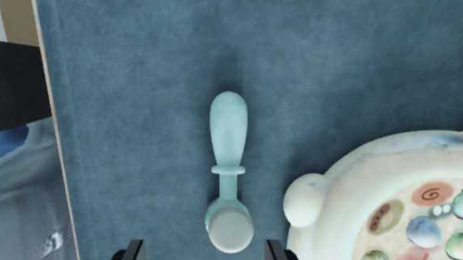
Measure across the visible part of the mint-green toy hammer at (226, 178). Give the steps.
True span: about 12.5 cm
Opposite edges: (222, 92), (230, 252)
Span in pixels = sqrt((230 - 222)^2 + (252 - 92)^2) = 160 px
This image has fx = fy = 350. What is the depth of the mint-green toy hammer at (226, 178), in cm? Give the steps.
Depth = focal length * true span / span in pixels = 350 * 12.5 / 160 = 27.3 cm
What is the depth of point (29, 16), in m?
1.02
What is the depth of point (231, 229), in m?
0.26
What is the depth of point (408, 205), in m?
0.28
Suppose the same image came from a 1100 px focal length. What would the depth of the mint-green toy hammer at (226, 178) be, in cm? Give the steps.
Depth = focal length * true span / span in pixels = 1100 * 12.5 / 160 = 85.9 cm
